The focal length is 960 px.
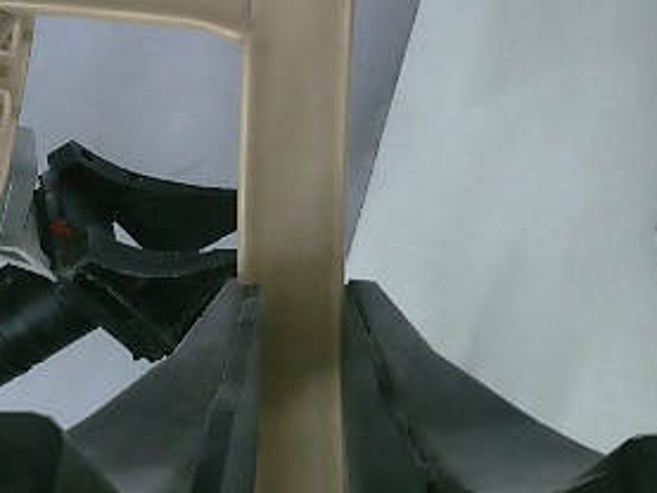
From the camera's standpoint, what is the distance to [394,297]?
707 millimetres

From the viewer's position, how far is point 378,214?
2.416ft

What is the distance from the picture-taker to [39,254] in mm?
475

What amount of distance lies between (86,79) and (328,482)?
0.612 meters

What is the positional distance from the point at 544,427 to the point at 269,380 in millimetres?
66

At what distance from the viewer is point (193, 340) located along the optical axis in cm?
11.2

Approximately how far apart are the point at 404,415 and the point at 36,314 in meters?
0.447

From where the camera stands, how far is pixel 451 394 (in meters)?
0.095

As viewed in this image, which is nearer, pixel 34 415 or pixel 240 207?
pixel 34 415

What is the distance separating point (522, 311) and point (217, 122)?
0.310m

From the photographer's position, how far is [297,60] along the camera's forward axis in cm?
13.9

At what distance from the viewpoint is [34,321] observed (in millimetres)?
509

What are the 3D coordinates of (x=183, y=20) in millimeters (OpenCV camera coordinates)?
(-20, -32, 135)

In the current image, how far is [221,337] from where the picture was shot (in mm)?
113

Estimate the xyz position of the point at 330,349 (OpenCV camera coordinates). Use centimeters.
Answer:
(0.0, 1.5, 14.3)

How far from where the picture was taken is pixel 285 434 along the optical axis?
146 mm

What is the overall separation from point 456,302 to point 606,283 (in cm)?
13.6

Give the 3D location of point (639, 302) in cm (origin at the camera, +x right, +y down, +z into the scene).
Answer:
(16.1, 2.9, 50.1)

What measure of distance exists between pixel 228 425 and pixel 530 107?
0.529m
